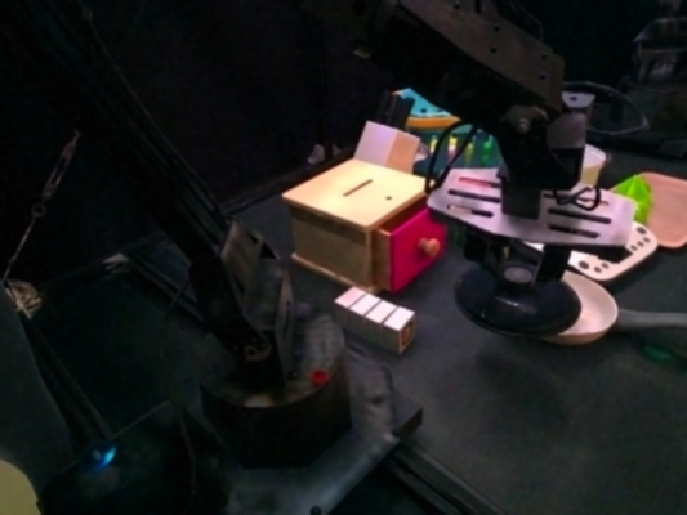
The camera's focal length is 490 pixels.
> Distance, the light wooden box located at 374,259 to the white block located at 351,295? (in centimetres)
6.2
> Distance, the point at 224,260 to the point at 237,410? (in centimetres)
11.6
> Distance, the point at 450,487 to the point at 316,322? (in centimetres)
17.9
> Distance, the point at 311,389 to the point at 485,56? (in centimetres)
25.1
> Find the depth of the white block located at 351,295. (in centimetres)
58.2
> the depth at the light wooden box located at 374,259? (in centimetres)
61.5
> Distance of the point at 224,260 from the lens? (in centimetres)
32.8
